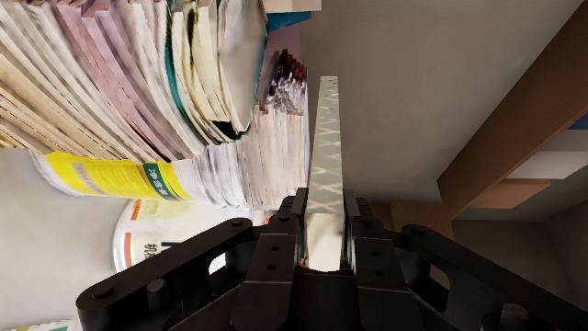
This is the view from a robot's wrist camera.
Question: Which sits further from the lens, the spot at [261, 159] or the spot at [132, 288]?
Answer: The spot at [261, 159].

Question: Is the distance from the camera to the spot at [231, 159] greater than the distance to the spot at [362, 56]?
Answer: No.

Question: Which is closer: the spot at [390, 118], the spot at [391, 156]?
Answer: The spot at [390, 118].

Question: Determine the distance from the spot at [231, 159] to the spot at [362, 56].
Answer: 1.1 m.

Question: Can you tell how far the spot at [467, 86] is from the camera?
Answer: 1.4 m.

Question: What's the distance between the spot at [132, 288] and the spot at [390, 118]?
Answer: 1.7 m.

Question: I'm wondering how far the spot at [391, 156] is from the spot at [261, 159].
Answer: 1.7 m.

